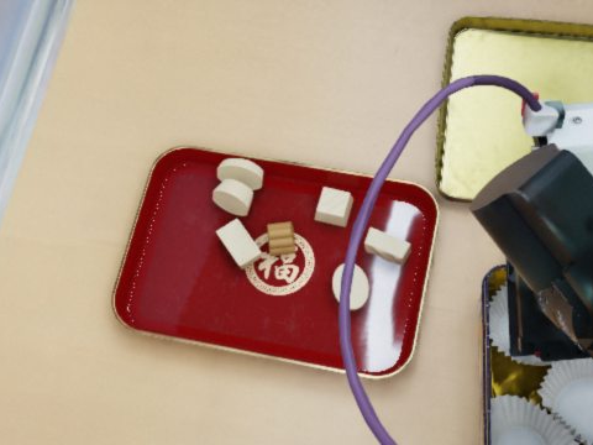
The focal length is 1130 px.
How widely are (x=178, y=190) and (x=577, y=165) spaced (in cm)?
43.2

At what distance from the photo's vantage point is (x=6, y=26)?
1.000m

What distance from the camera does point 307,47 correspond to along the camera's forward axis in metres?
0.989

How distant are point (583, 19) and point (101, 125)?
42.9cm

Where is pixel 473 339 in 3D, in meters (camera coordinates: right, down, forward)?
(0.137, 0.090, 0.868)

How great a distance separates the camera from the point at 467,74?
96.6cm

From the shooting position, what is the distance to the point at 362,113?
958 millimetres

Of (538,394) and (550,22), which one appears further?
(550,22)

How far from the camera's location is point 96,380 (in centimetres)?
87.5

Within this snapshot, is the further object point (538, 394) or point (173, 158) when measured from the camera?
point (173, 158)

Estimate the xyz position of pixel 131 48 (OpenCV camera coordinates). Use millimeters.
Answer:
(-147, -154, 1001)

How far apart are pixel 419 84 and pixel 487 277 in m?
0.212

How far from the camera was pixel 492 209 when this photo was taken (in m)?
0.595

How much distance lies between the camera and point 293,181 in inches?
36.62

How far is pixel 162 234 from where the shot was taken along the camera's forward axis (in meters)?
0.919

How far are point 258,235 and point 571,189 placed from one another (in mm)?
380

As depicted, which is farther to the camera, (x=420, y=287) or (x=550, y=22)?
(x=550, y=22)
